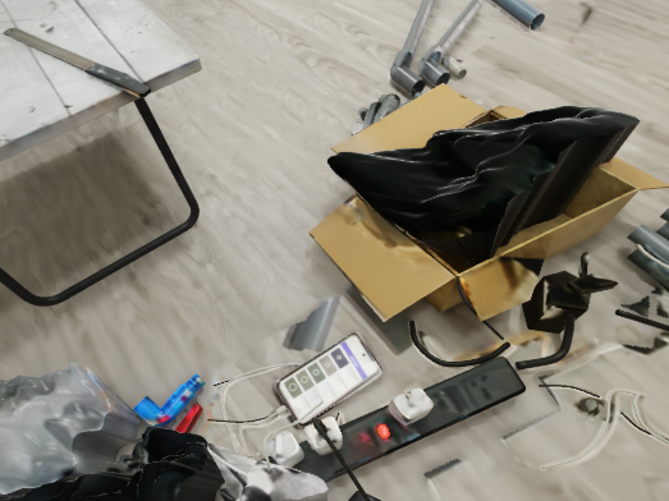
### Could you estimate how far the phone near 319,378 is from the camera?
It's roughly 56.2 centimetres from the lens.

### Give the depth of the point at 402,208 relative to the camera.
It's roughly 57.0 centimetres from the lens.

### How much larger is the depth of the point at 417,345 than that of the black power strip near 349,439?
Roughly 10.6 centimetres.

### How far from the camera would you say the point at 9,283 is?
58.3 centimetres or so.

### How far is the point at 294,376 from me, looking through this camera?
Around 56.5 centimetres.

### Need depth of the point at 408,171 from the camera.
About 60.3 centimetres.

